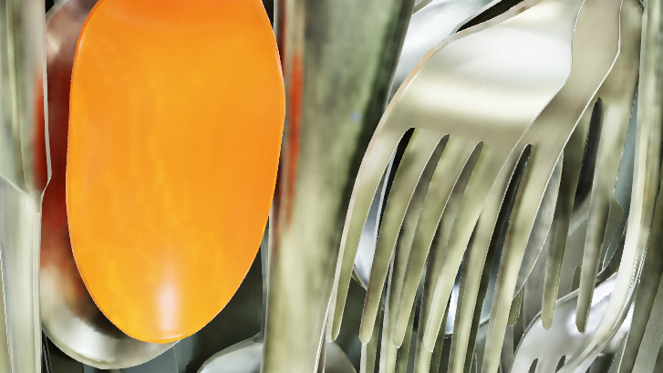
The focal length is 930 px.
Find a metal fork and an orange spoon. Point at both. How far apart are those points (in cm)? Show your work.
Metal fork: pixel (456, 80), depth ≈ 14.0 cm
Orange spoon: pixel (177, 121), depth ≈ 14.3 cm
Difference across the image ≈ 4.3 cm
Depth difference = 14.3 − 14.0 = 0.3 cm
Straight-line distance = √(difference across the image² + depth difference²) = √(4.3² + 0.3²) = 4.3 cm
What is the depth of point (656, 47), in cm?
15.9
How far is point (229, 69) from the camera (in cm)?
14.0
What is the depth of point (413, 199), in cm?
16.0
